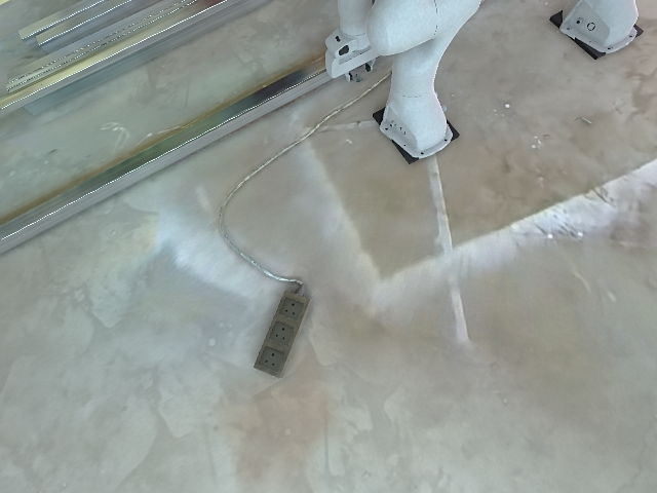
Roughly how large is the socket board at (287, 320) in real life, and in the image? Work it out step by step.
Physical size ≈ 23.7 cm
Endpoints: (267, 373), (303, 283)
Size in the image = √((303 - 267)² + (373 - 283)²) = 97 px
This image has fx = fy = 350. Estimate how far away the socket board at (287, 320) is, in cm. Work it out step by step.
Distance from the camera = focal length · physical size / size in the image = 350 · 23.7 / 97 = 85.5 cm
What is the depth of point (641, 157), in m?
0.951
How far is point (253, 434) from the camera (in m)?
0.839
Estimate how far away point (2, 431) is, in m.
0.906
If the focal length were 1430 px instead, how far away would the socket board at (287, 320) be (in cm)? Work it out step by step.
Distance from the camera = focal length · physical size / size in the image = 1430 · 23.7 / 97 = 349.4 cm
